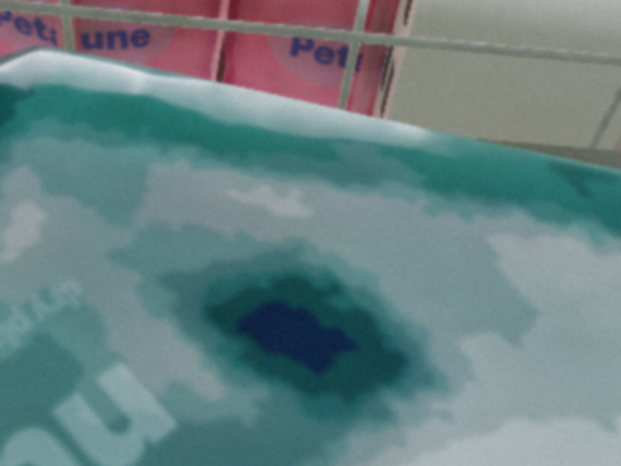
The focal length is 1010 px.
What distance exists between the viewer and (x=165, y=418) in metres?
0.136

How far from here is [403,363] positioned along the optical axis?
5.74 inches

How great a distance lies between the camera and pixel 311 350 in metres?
0.145

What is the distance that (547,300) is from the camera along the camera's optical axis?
15.7cm

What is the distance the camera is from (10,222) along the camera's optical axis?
151mm

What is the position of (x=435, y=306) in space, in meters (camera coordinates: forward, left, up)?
(0.153, -0.019, -0.011)

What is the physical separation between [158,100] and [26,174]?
0.092ft

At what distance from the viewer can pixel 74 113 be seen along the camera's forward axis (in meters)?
0.168

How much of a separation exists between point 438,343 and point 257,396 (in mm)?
29

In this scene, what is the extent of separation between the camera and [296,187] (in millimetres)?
164

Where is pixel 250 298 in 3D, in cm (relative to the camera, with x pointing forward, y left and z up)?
(14.9, 0.9, -1.0)

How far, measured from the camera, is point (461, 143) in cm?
18.2

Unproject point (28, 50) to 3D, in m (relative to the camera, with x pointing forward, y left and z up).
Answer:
(0.186, 0.053, 0.034)

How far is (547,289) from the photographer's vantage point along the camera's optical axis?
15.8 centimetres
